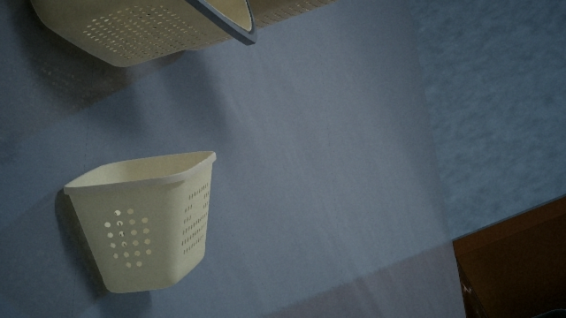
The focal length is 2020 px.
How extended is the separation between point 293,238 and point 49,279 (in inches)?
42.78

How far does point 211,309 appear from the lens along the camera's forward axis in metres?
2.546

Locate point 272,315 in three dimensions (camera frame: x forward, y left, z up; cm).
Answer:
(281.3, 1.4, -21.8)

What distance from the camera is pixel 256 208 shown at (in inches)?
116.92

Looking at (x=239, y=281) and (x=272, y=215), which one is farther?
(x=272, y=215)

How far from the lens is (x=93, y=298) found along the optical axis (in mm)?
2149

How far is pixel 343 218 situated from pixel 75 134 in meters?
1.261

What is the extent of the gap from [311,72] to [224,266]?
1136 mm

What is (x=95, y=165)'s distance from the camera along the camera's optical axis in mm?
2333

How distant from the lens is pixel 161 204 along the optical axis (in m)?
2.143

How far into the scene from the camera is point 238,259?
2760mm

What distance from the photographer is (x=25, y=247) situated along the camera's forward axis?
202.0cm

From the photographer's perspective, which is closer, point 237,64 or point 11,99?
point 11,99

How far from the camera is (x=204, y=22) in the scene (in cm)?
243.7

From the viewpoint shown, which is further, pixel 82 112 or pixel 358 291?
pixel 358 291

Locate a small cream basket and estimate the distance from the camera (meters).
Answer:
(156, 186), 2.137 meters

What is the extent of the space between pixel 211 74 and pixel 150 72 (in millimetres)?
325

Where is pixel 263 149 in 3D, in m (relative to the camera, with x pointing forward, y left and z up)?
(3.153, 0.031, 0.014)
